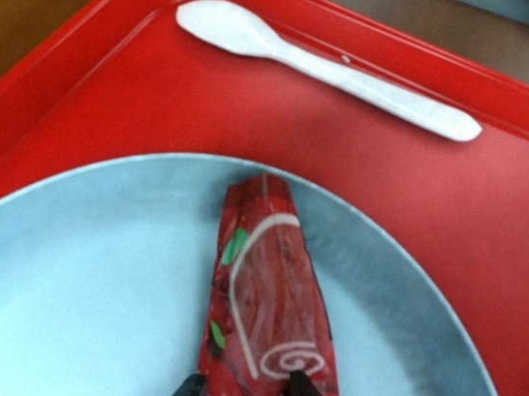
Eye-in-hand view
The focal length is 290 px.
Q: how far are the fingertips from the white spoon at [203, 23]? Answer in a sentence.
The fingertips are 0.156 m from the white spoon.
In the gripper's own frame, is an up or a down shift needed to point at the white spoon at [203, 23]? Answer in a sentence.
Move the gripper up.
